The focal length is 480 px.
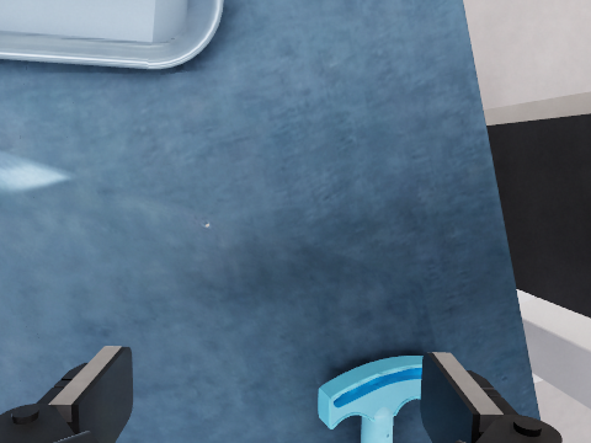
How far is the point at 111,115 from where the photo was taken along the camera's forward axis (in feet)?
0.71

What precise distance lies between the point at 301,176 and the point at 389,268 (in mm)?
67

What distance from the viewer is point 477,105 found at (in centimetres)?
25.1

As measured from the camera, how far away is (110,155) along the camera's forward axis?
217 mm

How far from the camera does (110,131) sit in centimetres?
21.6

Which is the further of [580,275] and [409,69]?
[580,275]

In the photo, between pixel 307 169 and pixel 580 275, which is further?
pixel 580 275

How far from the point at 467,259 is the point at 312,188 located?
93 millimetres

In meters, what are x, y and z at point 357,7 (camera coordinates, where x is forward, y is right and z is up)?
(0.232, 0.029, 0.102)

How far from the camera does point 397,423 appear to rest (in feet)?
0.87

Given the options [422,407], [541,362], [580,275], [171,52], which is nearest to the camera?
[422,407]

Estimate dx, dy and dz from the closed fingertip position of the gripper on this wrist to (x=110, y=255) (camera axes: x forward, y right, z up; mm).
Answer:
(74, -81, 30)

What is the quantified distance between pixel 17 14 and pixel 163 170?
8.9cm

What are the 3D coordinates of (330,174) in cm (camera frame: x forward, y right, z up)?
(24.0, 1.7, 2.3)

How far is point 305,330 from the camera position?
0.25 m

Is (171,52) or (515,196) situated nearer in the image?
(171,52)

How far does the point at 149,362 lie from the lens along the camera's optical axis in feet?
0.76

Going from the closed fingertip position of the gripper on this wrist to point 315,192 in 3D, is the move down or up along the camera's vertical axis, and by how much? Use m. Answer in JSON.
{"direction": "up", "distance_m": 0.060}

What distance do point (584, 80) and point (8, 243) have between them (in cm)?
118.4

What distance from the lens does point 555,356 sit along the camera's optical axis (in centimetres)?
59.9

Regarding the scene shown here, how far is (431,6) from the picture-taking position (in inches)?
9.44

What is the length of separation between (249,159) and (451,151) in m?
0.10

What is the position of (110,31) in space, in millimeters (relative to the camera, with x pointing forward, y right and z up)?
(210, -82, 84)

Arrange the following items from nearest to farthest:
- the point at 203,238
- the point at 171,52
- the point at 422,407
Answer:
the point at 422,407
the point at 171,52
the point at 203,238

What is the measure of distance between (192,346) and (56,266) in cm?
7.5

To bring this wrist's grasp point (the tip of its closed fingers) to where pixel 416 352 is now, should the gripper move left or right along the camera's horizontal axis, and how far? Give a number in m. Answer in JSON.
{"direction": "right", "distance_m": 0.070}

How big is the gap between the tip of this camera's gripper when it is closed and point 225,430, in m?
0.12
